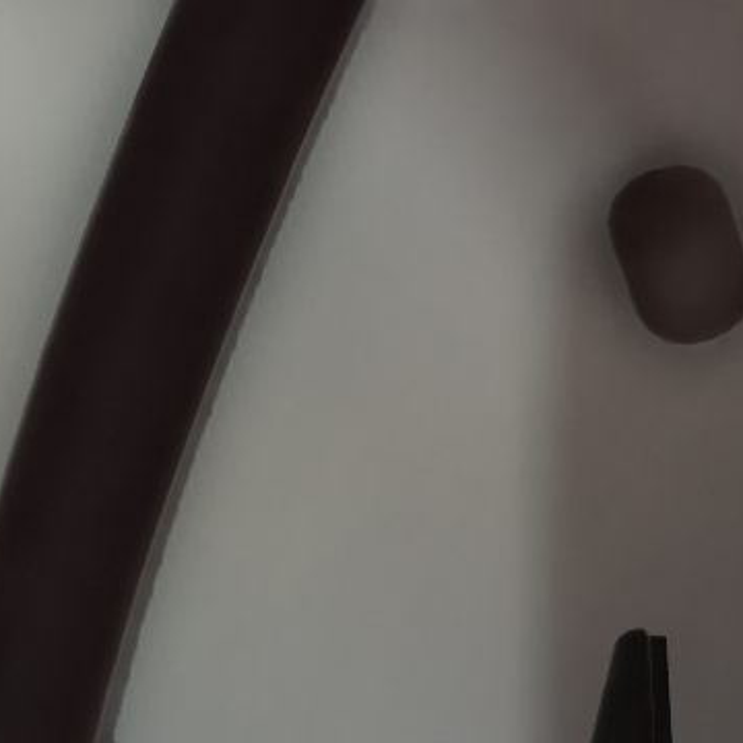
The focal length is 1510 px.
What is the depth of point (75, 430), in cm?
14.1
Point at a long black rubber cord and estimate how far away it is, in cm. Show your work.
Location: (19, 657)
Edge pixels: (47, 333), (208, 391)
Apparent size = √((208 − 47)² + (391 − 333)²) = 171 px
Real size ≈ 1.6 cm
Depth = focal length × real size / apparent size = 1510 × 1.6 / 171 = 14.1 cm
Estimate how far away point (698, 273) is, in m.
0.144
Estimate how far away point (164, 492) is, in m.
0.148
